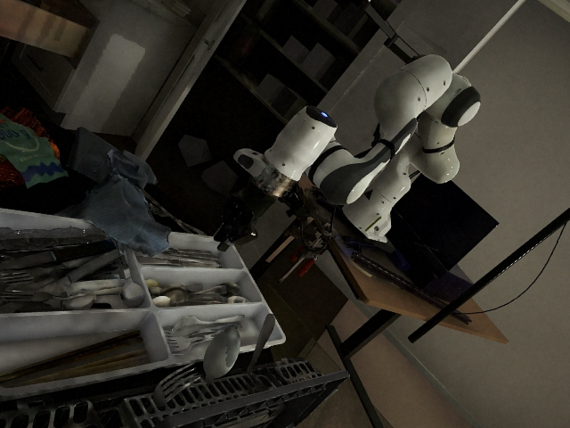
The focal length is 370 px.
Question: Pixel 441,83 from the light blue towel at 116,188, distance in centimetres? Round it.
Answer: 72 cm

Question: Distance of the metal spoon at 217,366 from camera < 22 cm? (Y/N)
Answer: N

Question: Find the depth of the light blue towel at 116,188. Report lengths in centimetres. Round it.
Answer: 71 cm

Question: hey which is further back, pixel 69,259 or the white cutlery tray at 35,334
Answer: pixel 69,259

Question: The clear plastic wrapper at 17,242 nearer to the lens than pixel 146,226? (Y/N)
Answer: Y

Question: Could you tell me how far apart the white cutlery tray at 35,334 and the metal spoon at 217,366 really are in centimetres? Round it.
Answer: 25 cm

